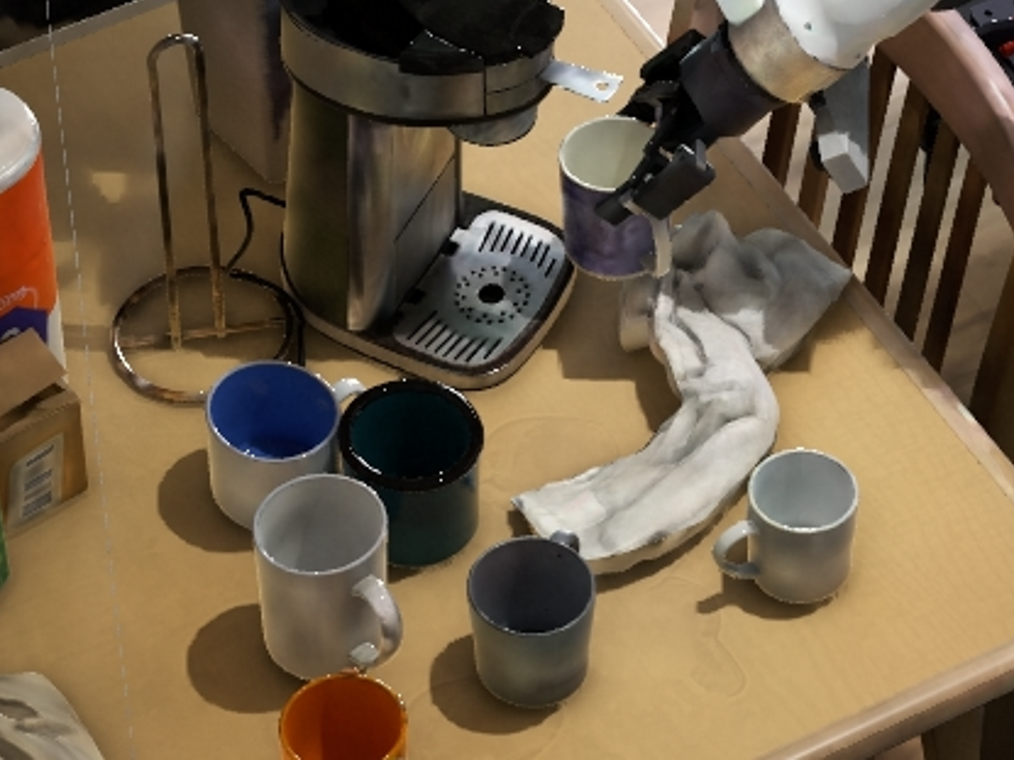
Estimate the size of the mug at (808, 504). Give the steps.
True size ≈ 10.6 cm
Edges: (765, 591), (832, 457)
Size in the image = √((832 − 765)² + (591 − 457)²) = 150 px
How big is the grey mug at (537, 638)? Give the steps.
True size ≈ 11.7 cm
Edges: (523, 537), (547, 706)
Size in the image = √((547 − 523)² + (706 − 537)²) = 171 px
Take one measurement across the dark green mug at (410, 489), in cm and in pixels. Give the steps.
True size ≈ 13.3 cm
Edges: (410, 378), (410, 566)
Size in the image = 566 − 378 = 188 px
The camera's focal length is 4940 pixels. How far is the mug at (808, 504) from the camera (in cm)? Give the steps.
Depth = focal length × true size / size in the image = 4940 × 10.6 / 150 = 349.1 cm
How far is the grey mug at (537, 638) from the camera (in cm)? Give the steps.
Depth = focal length × true size / size in the image = 4940 × 11.7 / 171 = 338.0 cm
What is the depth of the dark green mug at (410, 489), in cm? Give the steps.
Depth = focal length × true size / size in the image = 4940 × 13.3 / 188 = 349.5 cm
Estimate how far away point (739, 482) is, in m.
3.516
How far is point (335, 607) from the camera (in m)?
3.358
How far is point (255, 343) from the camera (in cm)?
364.0
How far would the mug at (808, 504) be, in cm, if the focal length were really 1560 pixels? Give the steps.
Depth = focal length × true size / size in the image = 1560 × 10.6 / 150 = 110.2 cm
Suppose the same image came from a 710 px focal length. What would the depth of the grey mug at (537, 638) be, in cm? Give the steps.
Depth = focal length × true size / size in the image = 710 × 11.7 / 171 = 48.6 cm
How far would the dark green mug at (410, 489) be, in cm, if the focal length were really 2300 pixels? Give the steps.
Depth = focal length × true size / size in the image = 2300 × 13.3 / 188 = 162.7 cm
